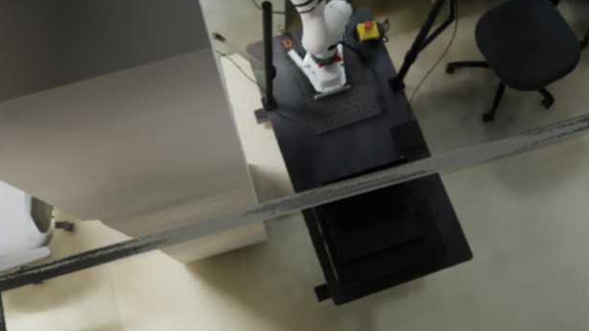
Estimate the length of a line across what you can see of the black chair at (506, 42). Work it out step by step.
Physical size ≈ 48.1 cm
Opposite edges: (489, 9), (530, 90)
Size in pixels = √((530 - 489)² + (90 - 9)²) = 91 px
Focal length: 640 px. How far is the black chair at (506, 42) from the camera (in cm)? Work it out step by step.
Distance = focal length · physical size / size in pixels = 640 · 48.1 / 91 = 338.3 cm
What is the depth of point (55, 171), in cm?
137.2
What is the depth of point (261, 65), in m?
2.44
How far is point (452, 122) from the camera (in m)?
3.67
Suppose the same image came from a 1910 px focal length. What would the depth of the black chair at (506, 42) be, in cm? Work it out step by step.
Distance = focal length · physical size / size in pixels = 1910 · 48.1 / 91 = 1009.6 cm
